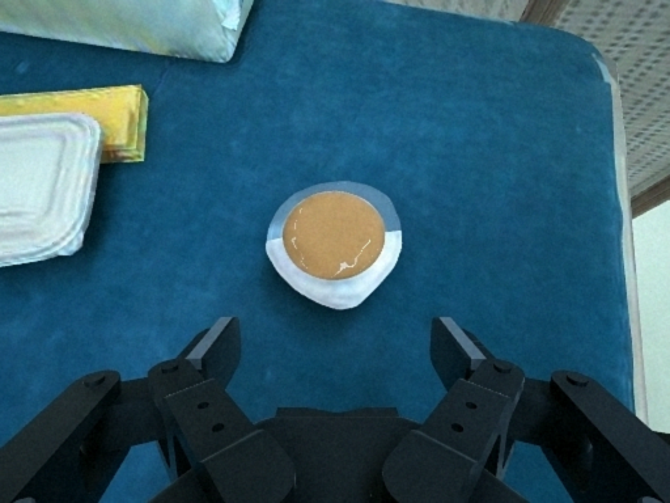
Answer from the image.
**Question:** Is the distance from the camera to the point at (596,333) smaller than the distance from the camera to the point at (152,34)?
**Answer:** yes

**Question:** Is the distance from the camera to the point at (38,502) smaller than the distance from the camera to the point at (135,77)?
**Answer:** yes

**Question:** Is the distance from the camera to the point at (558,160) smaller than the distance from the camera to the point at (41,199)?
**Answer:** no

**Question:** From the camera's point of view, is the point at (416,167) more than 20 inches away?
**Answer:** no

